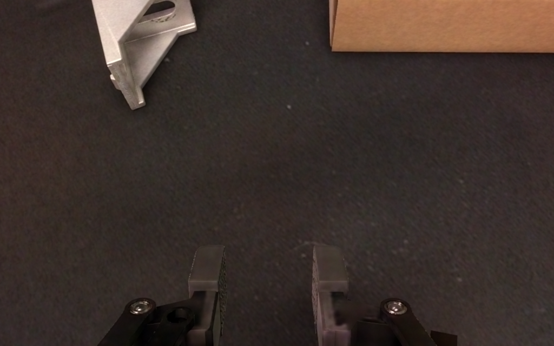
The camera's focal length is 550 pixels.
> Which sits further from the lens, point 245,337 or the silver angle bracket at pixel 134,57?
silver angle bracket at pixel 134,57
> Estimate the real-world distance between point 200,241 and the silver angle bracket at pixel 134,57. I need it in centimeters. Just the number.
9
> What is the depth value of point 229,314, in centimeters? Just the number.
21
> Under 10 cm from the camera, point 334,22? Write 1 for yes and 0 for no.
0
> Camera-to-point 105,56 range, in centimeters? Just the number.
21
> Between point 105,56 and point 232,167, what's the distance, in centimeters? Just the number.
7
